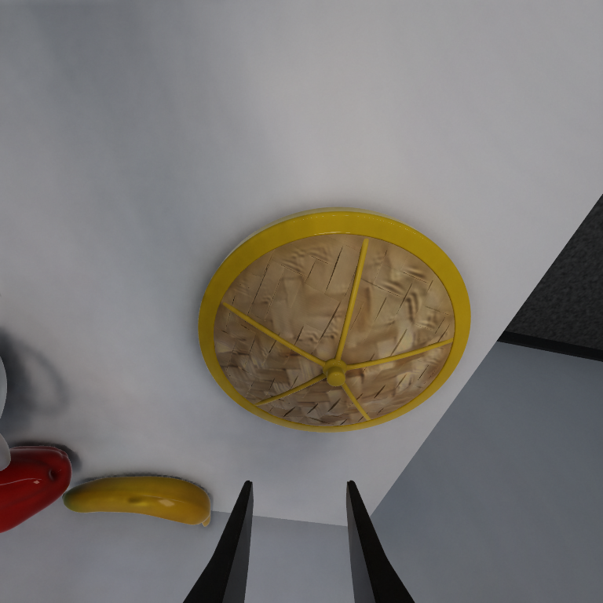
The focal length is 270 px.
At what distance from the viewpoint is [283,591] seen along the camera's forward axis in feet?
1.15

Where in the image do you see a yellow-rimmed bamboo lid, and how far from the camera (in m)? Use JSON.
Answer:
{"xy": [281, 328], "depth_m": 0.198}

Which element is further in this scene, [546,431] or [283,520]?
[546,431]

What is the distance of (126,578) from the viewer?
1.089 feet

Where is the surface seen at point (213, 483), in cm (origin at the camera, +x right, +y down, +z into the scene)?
(-11.8, 24.3, 36.4)

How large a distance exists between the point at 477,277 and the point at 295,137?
0.17m

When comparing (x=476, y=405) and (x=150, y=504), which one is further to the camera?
(x=476, y=405)

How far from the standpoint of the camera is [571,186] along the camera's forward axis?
17.9cm

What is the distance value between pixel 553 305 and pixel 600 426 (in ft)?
1.61

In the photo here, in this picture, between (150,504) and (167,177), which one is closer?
(167,177)

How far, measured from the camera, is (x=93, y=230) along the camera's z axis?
0.646 ft

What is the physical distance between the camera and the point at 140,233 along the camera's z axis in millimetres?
198

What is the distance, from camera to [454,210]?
0.19 meters

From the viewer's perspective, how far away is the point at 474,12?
139 millimetres

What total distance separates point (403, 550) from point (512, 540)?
20.8 centimetres

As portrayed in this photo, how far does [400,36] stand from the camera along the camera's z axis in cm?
14.4

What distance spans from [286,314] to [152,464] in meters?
0.30

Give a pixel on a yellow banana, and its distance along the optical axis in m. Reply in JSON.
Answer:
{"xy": [143, 491], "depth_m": 0.328}

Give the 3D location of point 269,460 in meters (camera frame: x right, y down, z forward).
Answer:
(-0.039, 0.196, 0.337)
